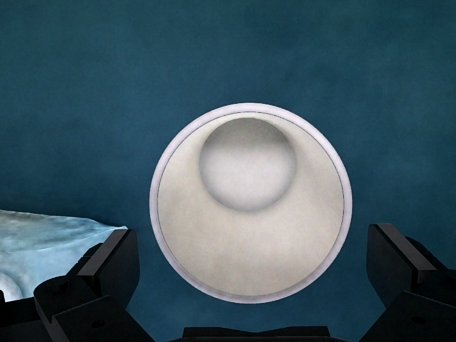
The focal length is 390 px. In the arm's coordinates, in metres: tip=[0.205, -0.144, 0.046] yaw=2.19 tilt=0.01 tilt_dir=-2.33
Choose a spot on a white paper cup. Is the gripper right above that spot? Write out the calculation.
White paper cup: at (231, 205)
Going straight down, the gripper lands at: (248, 194)
Gap right in the image ≈ -0.010 m
Gap up in the image ≈ -0.006 m
Image right, in the arm's axes = (cos(yaw), sin(yaw)) = (cos(2.19), sin(2.19)) = (-0.580, 0.814)
Image up, in the arm's axes = (-sin(yaw), cos(yaw)) = (-0.814, -0.580)
Move = gap right × image right + gap up × image up = -0.010 × (-0.580, 0.814) + (-0.006) × (-0.814, -0.580) = (0.011, -0.005) m
Goal = tip + move = (0.205, -0.144) + (0.011, -0.005) = (0.216, -0.149) m
Distance to move = √(0.011² + (-0.005)²) = 0.012 m
Lined up (within 0.02 m)? 0.012 < 0.02, so yes
